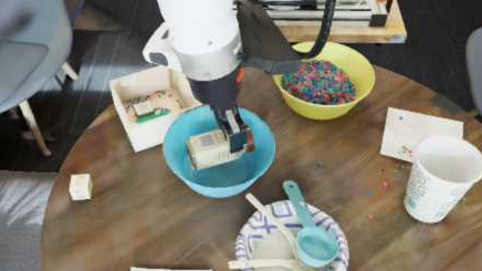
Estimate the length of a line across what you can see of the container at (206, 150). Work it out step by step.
True size ≈ 5.4 cm
Edges: (211, 130), (220, 163)
Apparent size = sqrt((220 - 211)^2 + (163 - 130)^2) = 34 px
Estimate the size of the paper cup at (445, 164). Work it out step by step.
True size ≈ 12.9 cm
Edges: (405, 206), (467, 141)
Apparent size = sqrt((467 - 405)^2 + (206 - 141)^2) = 90 px
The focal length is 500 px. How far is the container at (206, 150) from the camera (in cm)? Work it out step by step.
Distance = focal length * true size / apparent size = 500 * 5.4 / 34 = 79.4 cm
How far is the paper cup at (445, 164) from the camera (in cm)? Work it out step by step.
Distance = focal length * true size / apparent size = 500 * 12.9 / 90 = 71.7 cm
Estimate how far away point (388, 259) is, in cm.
71.2
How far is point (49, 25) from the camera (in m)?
2.191
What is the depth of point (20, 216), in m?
1.568
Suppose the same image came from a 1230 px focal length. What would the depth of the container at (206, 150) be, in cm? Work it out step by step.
Distance = focal length * true size / apparent size = 1230 * 5.4 / 34 = 195.4 cm
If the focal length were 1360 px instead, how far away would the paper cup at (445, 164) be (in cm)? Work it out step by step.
Distance = focal length * true size / apparent size = 1360 * 12.9 / 90 = 194.9 cm
